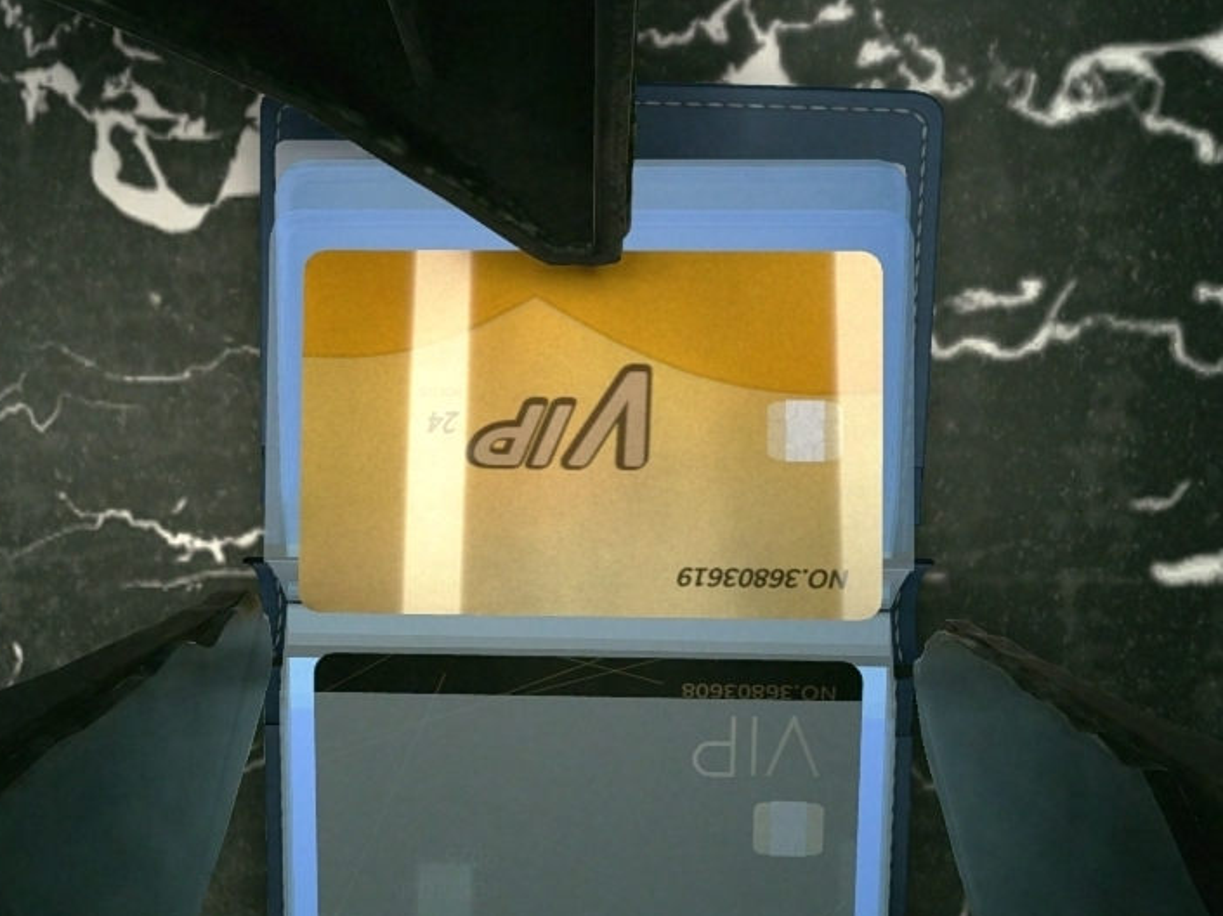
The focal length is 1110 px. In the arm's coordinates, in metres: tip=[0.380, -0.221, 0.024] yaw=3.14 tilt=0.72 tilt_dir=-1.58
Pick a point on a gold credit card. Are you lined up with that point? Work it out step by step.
Gold credit card: pixel (552, 465)
Where the gripper would land if lowered vertically: (594, 567)
Error right in the picture ≈ -0.007 m
Error up in the picture ≈ 0.015 m
Picture right, in the arm's axes = (cos(yaw), sin(yaw)) = (cos(3.14), sin(3.14)) = (-1.000, 0.002)
Picture up, in the arm's axes = (-sin(yaw), cos(yaw)) = (-0.002, -1.000)
Move = error right * picture right + error up * picture up = -0.007 * (-1.000, 0.002) + 0.015 * (-0.002, -1.000) = (0.007, -0.015) m
Target = tip + move = (0.380, -0.221) + (0.007, -0.015) = (0.387, -0.236) m
Length of the move = sqrt(0.007^2 + (-0.015)^2) = 0.017 m
Lined up (within 0.02 m)? 0.017 < 0.02, so yes
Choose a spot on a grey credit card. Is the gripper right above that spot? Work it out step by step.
Grey credit card: pixel (665, 673)
Where the gripper would land if lowered vertically: (594, 567)
Error right in the picture ≈ 0.011 m
Error up in the picture ≈ -0.018 m
Picture right, in the arm's axes = (cos(yaw), sin(yaw)) = (cos(3.14), sin(3.14)) = (-1.000, 0.002)
Picture up, in the arm's axes = (-sin(yaw), cos(yaw)) = (-0.002, -1.000)
Move = error right * picture right + error up * picture up = 0.011 * (-1.000, 0.002) + (-0.018) * (-0.002, -1.000) = (-0.011, 0.018) m
Target = tip + move = (0.380, -0.221) + (-0.011, 0.018) = (0.369, -0.203) m
Length of the move = sqrt((-0.011)^2 + 0.018^2) = 0.021 m
Lined up (within 0.02 m)? 0.021 >= 0.02, so no
